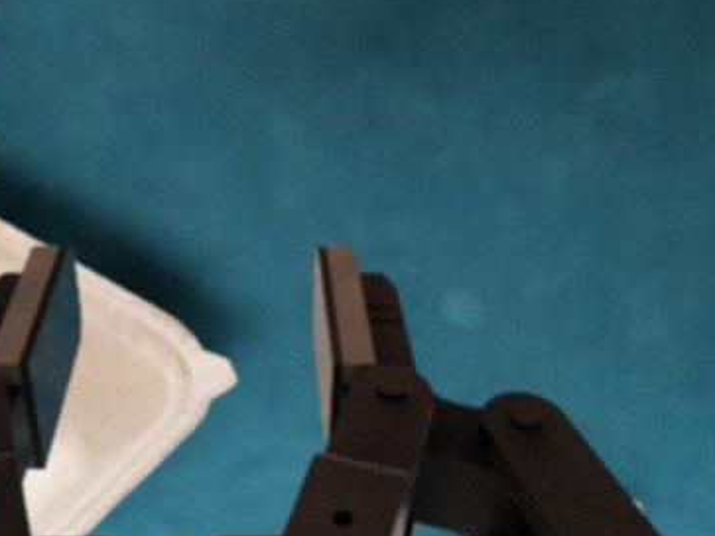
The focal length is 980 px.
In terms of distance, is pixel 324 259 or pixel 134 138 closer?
pixel 324 259

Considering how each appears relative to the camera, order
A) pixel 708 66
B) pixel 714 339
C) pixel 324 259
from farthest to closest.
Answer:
pixel 714 339, pixel 708 66, pixel 324 259

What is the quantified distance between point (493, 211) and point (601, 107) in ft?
0.141

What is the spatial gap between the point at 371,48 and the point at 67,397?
12.6cm

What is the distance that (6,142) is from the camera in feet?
0.899

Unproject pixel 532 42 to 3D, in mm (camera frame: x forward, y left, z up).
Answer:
(265, -46, 60)

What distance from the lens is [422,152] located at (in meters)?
0.283

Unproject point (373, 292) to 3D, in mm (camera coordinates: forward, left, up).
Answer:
(173, -3, -4)

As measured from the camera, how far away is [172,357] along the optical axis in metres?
0.285

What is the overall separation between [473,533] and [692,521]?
0.868ft

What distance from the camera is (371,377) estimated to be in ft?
0.478

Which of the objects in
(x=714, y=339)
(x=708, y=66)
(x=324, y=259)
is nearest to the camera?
(x=324, y=259)

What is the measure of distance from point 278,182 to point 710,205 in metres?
0.127

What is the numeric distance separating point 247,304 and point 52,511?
8.7cm

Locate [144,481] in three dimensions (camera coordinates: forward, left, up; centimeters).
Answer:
(35.9, 7.9, -7.9)

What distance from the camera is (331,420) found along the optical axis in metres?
0.156

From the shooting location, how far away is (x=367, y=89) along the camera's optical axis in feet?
0.887

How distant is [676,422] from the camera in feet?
1.151

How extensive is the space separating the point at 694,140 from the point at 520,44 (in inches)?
2.35

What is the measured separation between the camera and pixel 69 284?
6.86 inches

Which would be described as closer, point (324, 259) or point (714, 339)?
point (324, 259)

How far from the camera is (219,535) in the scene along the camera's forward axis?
1.240ft
